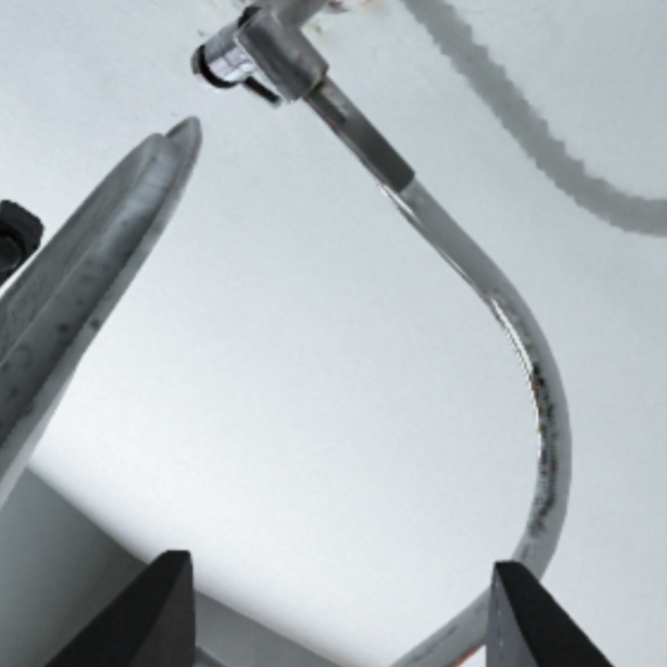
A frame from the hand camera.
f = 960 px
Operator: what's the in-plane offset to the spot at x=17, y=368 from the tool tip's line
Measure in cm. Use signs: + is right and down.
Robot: [-5.2, +0.0]
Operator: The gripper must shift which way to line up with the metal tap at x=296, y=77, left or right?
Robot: left
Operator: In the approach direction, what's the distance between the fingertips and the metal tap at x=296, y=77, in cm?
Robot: 32.9
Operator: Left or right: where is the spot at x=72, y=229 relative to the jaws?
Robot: left
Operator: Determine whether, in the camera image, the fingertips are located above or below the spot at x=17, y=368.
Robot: below
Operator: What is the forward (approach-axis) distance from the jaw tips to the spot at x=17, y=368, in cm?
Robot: 4.7
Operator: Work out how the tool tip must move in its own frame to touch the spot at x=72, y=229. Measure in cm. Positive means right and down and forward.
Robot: [-10.3, +5.5, +23.3]
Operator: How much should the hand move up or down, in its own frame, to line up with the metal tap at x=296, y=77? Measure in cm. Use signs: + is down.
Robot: +2.2
